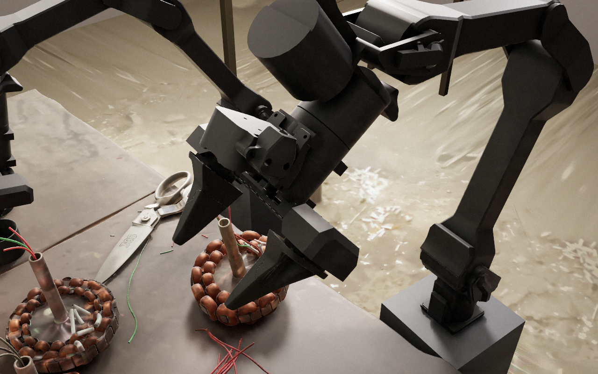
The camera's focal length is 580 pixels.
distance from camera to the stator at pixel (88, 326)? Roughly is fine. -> 73 centimetres
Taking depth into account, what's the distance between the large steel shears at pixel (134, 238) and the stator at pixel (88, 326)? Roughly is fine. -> 21 centimetres
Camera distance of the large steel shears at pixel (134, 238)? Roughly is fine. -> 92 centimetres
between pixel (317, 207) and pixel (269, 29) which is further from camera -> pixel (317, 207)
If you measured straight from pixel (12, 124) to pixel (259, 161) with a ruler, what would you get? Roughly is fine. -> 99 centimetres
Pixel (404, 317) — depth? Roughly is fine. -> 81 centimetres
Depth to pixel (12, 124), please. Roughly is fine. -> 120 centimetres
